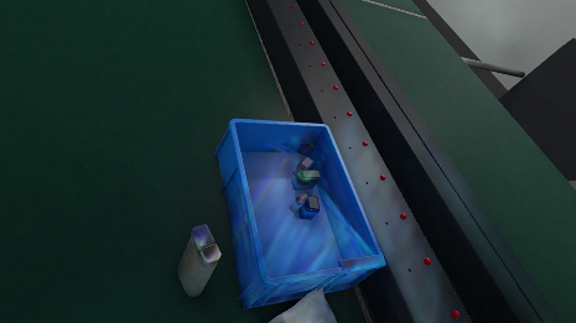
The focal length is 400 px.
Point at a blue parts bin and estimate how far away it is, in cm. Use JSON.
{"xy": [330, 239], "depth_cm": 44.4}
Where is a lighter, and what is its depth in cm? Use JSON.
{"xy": [201, 255], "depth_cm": 31.2}
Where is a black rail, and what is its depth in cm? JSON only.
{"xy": [305, 78], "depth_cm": 56.6}
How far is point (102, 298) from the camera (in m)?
0.313
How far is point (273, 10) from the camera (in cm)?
67.2
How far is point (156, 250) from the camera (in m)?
0.358
